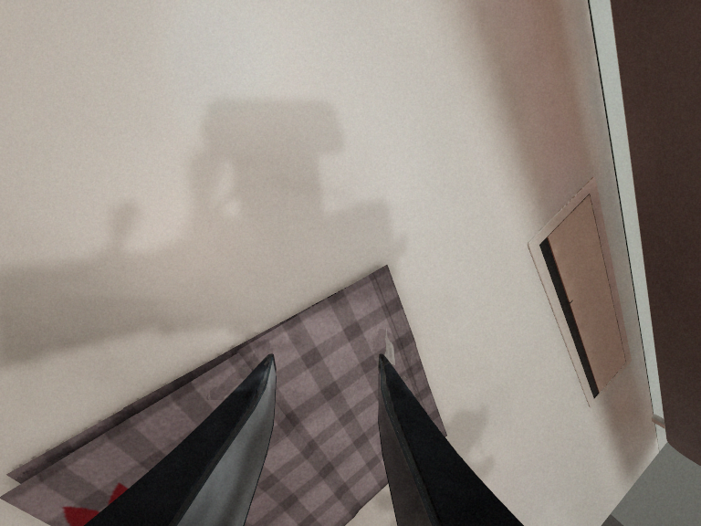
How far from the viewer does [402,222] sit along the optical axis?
227mm

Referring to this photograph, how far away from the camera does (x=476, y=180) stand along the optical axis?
24.5 cm

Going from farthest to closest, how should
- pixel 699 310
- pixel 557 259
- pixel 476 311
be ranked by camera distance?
pixel 699 310, pixel 557 259, pixel 476 311

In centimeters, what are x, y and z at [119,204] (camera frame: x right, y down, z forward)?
(-13.3, -3.4, 15.3)

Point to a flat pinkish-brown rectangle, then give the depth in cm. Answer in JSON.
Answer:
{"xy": [570, 245], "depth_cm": 32.1}

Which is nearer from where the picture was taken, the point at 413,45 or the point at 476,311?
the point at 413,45

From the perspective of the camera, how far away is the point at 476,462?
37.2cm

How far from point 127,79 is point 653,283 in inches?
23.75

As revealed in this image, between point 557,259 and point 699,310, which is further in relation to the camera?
point 699,310

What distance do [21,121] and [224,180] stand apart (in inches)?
3.63

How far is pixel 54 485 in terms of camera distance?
0.161 meters

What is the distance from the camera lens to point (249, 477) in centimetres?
7.7

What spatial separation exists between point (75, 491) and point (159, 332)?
107mm

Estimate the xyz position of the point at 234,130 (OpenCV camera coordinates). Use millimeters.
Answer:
(-72, -83, 165)

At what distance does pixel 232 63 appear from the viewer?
0.156 metres

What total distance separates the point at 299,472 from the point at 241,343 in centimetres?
13.8

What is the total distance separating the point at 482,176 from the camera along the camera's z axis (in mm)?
247

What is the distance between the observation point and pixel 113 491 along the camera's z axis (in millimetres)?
175
